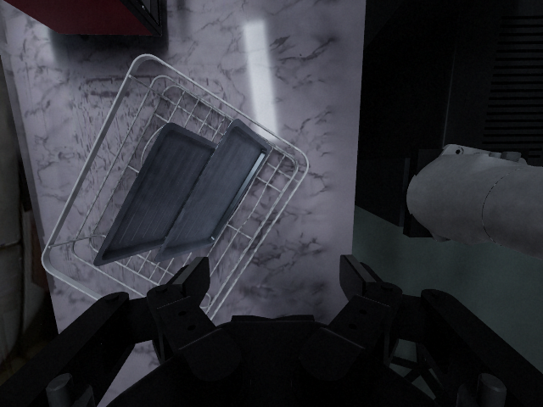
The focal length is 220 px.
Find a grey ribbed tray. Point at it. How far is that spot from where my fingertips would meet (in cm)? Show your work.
Where the fingertips would meet: at (274, 265), depth: about 15.0 cm
Grey ribbed tray: at (203, 209), depth: about 34.7 cm
Forward = object depth - fingertip depth = 34.7 - 15.0 = 19.7 cm
Right of the fingertips: about -10.9 cm
Down from the fingertips: about -3.2 cm
Total distance = sqrt(forward^2 + right^2 + down^2) = sqrt(19.7^2 + (-10.9)^2 + (-3.2)^2) = 22.7 cm
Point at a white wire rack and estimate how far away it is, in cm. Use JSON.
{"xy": [125, 81], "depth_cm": 32.1}
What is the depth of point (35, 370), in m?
0.061
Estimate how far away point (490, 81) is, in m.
0.489
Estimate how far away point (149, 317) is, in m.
0.094
